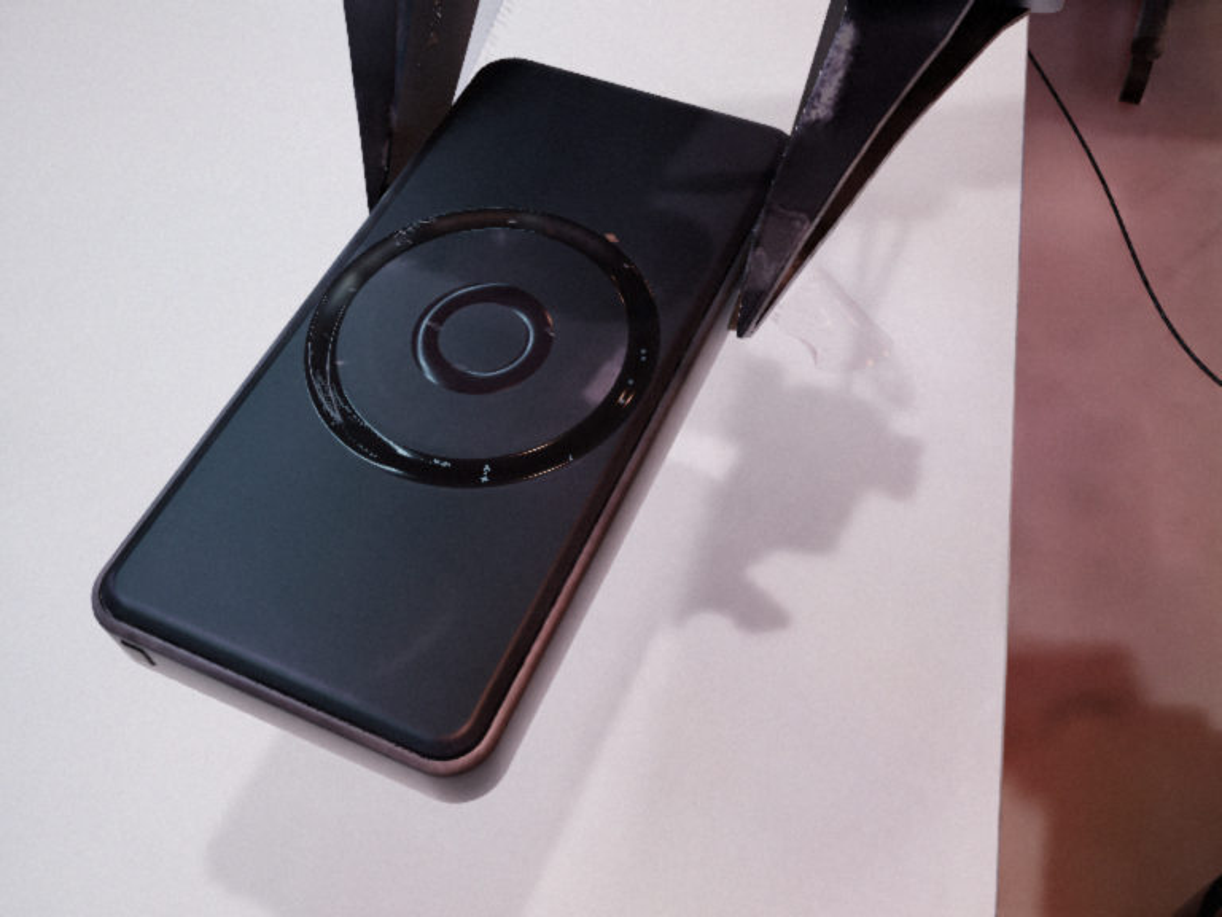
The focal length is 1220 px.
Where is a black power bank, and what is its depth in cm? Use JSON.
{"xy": [354, 507], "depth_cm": 19.3}
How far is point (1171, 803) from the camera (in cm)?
103.7
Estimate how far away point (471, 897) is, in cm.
27.9
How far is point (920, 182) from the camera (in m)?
0.407
